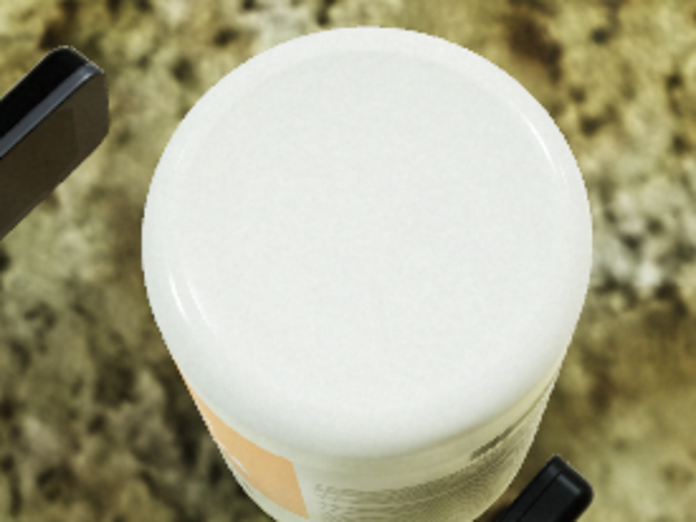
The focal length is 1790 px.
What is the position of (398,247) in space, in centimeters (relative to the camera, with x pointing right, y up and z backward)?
(0.6, 0.2, -19.7)

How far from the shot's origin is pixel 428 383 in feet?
0.63

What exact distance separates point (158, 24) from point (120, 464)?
0.08m

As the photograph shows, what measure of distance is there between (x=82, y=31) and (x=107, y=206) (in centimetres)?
3.3

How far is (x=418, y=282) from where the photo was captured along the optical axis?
19.6cm

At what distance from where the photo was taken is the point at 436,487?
21.7cm

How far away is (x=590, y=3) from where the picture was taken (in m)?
0.32

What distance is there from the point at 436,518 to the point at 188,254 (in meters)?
0.07

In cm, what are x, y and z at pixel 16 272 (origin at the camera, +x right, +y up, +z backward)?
(-5.7, -0.2, -30.6)

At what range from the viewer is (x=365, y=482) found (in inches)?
8.10

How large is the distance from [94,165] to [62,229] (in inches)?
0.50

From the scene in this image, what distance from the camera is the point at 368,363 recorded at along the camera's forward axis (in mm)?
193

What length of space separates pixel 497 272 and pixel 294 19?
0.437ft

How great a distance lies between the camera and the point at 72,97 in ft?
0.78

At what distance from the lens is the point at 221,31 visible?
318 mm

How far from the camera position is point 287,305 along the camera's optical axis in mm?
195

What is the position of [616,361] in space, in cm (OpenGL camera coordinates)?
(4.4, -1.7, -29.9)
